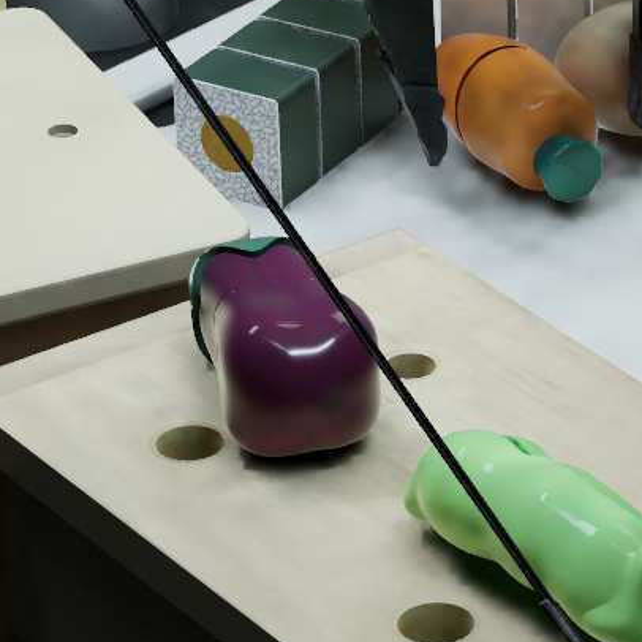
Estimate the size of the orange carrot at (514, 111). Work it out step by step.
True span ~ 5.3 cm
Opposite edges: (472, 69), (592, 189)
Span in the image = sqrt((592 - 472)**2 + (189 - 69)**2) = 170 px
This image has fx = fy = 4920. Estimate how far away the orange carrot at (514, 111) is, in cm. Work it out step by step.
Distance = focal length * true span / span in the image = 4920 * 5.3 / 170 = 153.4 cm
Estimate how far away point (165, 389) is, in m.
1.116
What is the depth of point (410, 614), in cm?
103.6
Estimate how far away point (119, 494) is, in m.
1.076
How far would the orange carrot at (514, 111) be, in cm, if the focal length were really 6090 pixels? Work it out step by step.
Distance = focal length * true span / span in the image = 6090 * 5.3 / 170 = 189.9 cm
